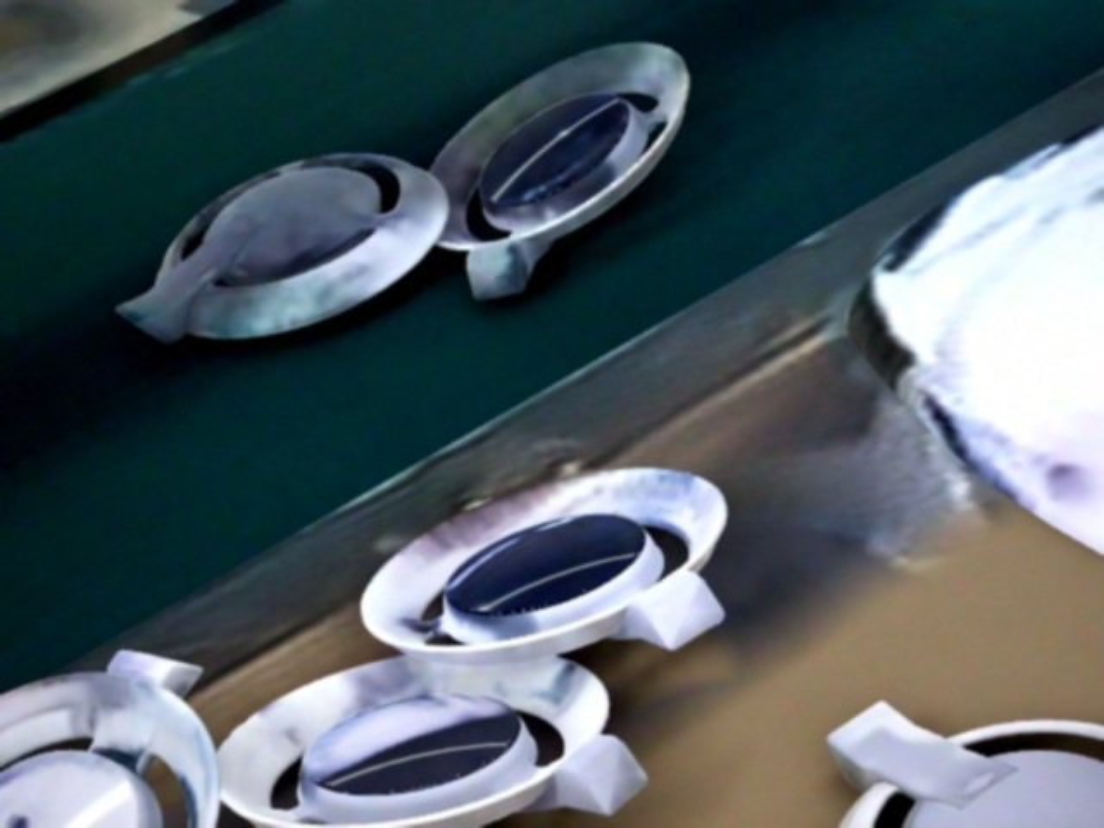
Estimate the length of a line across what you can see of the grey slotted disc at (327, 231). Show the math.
Actual size ≈ 14.9 cm
Endpoints: (126, 318), (439, 184)
Size in pixels = √((439 - 126)² + (318 - 184)²) = 340 px
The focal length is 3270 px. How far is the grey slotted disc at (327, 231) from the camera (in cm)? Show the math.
Depth = focal length · actual size / size in pixels = 3270 · 14.9 / 340 = 143.3 cm
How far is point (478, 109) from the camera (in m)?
1.527
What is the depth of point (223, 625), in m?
1.224
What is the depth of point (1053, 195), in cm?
133.7
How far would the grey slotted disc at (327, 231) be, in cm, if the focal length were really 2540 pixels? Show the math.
Depth = focal length · actual size / size in pixels = 2540 · 14.9 / 340 = 111.3 cm
